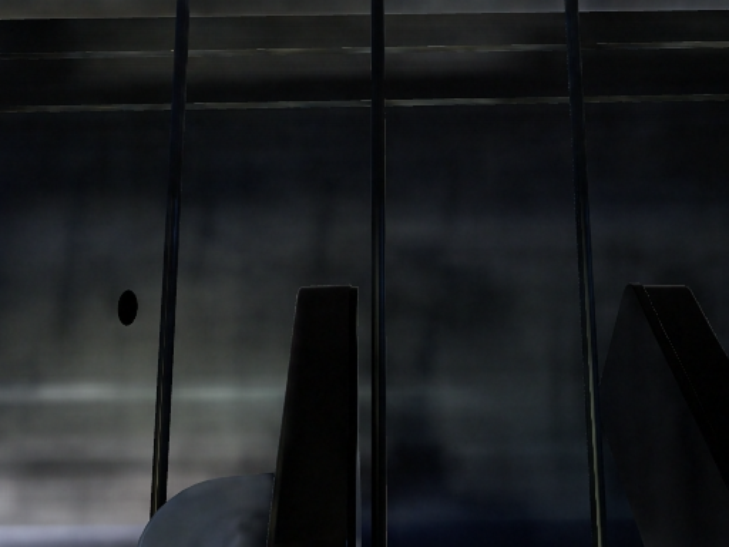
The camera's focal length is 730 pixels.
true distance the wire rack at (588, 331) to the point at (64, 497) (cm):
10.4
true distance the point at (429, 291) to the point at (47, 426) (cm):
7.8
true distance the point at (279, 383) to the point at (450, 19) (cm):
8.4
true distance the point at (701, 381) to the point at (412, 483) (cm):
7.4
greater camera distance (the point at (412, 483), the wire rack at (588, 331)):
point at (412, 483)
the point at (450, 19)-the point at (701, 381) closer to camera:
point at (701, 381)
